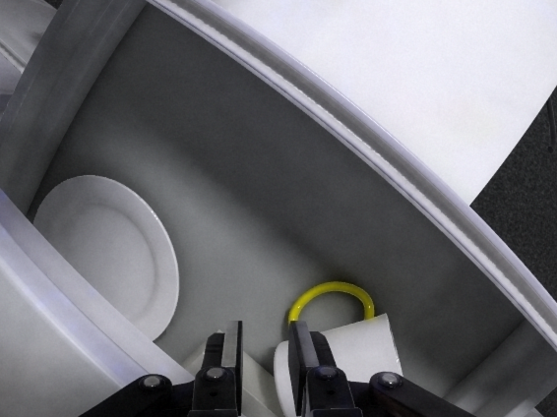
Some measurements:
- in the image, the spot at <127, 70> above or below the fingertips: above
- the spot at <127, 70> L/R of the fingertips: left
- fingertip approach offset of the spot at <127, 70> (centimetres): 21.7
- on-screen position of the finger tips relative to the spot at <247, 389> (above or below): above
